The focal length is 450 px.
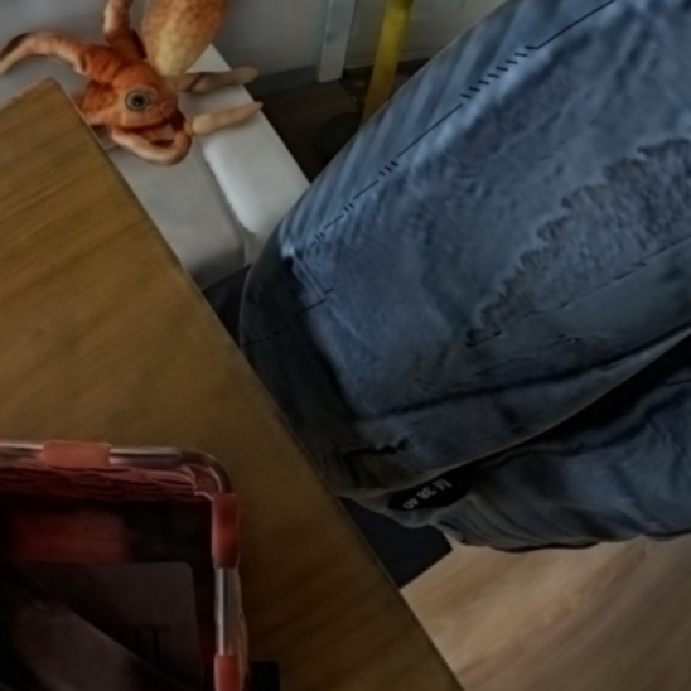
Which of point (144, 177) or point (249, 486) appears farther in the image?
point (144, 177)

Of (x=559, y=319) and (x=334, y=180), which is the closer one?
(x=559, y=319)

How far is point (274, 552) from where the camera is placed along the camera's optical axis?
15.6 cm

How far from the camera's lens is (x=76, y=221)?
0.597 feet

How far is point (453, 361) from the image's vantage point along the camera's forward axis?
0.139 meters

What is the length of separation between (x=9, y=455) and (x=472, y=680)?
1.346 metres

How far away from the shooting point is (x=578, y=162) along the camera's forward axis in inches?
3.38

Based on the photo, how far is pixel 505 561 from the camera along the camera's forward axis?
3.615ft

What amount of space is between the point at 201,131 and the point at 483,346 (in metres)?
0.865

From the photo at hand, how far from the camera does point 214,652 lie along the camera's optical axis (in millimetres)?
131

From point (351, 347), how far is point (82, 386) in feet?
0.361

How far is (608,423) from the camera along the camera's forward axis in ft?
0.623

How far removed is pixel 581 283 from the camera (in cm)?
9.8

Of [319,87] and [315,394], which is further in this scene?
[319,87]

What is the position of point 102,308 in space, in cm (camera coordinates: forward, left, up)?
(17.2, 10.2, 1.7)

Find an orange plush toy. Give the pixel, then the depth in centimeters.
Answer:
(170, 19), 60.9 centimeters

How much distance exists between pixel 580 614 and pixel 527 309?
1.449 metres

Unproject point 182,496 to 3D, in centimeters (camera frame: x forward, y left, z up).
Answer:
(13.3, 5.2, -4.9)
